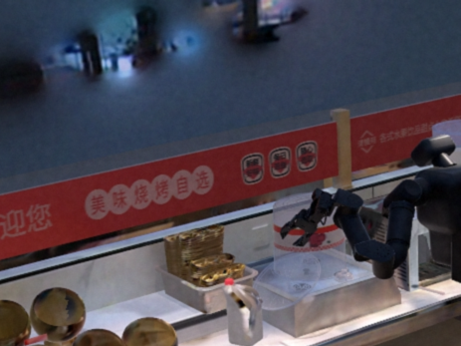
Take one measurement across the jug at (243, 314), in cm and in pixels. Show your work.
Physical size ≈ 13.5 cm
Opposite edges: (227, 316), (261, 312)
Size in the image = √((261 − 227)² + (316 − 312)²) = 34 px
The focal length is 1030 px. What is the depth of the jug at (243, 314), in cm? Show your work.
Distance from the camera = focal length × physical size ÷ size in the image = 1030 × 13.5 ÷ 34 = 409.0 cm
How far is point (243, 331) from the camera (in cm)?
393.8
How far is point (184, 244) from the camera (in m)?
4.08
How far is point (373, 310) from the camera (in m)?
4.16
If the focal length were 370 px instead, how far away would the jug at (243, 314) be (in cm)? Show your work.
Distance from the camera = focal length × physical size ÷ size in the image = 370 × 13.5 ÷ 34 = 146.9 cm
